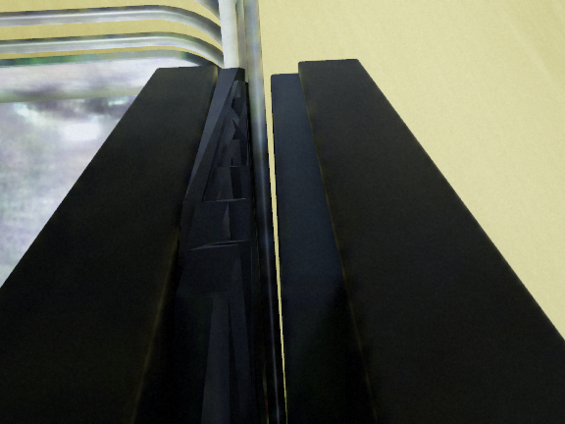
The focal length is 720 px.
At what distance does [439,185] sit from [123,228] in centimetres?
1.9

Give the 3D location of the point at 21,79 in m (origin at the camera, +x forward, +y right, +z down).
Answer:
(0.156, -0.057, -0.029)

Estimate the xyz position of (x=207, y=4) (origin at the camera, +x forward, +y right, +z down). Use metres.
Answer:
(0.124, -0.013, -0.036)

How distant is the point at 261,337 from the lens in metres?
0.072

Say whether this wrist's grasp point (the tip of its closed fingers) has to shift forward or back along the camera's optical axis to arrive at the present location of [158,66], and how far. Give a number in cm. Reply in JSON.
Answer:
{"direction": "forward", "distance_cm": 7.4}

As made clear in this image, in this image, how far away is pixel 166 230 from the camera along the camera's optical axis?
39mm

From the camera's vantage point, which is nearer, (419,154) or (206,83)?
(419,154)

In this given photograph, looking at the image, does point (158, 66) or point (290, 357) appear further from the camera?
point (158, 66)

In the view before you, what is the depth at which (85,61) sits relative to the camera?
0.499 feet

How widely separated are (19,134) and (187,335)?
14.0 cm

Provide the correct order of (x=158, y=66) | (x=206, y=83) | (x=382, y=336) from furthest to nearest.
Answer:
(x=158, y=66)
(x=206, y=83)
(x=382, y=336)

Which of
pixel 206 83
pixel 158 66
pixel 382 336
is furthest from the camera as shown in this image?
pixel 158 66

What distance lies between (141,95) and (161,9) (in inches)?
2.94

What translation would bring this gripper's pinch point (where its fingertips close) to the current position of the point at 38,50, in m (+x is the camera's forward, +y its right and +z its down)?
(0.062, -0.047, -0.030)

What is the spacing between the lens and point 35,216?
6.14 inches

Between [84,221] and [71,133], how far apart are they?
127 mm

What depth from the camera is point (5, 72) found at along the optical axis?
15.3 cm

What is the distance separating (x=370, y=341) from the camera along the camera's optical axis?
0.029 metres

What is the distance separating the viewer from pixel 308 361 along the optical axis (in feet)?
0.119

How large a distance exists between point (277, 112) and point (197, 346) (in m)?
0.032

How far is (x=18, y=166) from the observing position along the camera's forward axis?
0.521 ft

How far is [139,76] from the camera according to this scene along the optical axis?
0.159 m

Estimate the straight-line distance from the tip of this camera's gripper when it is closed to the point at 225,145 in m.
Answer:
0.027

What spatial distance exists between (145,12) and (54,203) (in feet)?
0.159

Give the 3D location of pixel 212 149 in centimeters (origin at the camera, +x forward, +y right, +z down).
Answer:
(5.2, -0.5, -0.4)

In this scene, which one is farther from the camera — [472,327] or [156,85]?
[156,85]
